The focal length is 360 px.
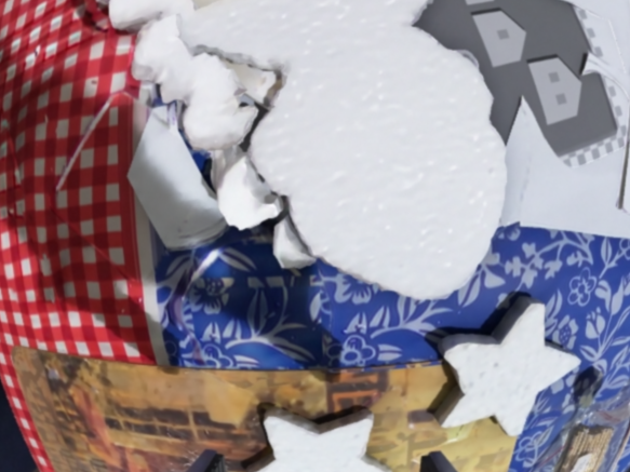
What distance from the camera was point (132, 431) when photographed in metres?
0.176

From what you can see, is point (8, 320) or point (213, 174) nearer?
point (213, 174)

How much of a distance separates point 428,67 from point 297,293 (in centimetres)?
11.3

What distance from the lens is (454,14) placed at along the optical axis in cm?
14.2

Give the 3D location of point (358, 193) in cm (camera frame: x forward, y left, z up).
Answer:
(13.7, -1.6, 1.6)

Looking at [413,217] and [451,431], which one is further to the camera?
[451,431]

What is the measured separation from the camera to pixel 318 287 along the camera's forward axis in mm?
161

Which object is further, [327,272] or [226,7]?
[327,272]

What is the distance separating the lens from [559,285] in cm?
15.7

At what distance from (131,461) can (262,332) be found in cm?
13.6

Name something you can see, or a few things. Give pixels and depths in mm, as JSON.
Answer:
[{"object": "white styrofoam chunk", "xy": [227, 177], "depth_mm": 130}, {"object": "white star", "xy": [336, 445], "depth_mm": 162}]

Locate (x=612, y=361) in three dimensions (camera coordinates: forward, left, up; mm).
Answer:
(166, -186, -82)

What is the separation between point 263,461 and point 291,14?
0.216 meters

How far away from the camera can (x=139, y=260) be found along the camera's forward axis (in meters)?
0.162

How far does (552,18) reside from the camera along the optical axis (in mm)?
139

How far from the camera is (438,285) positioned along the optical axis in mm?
145

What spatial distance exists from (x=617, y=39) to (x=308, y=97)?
0.624ft

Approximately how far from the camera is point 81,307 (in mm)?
166
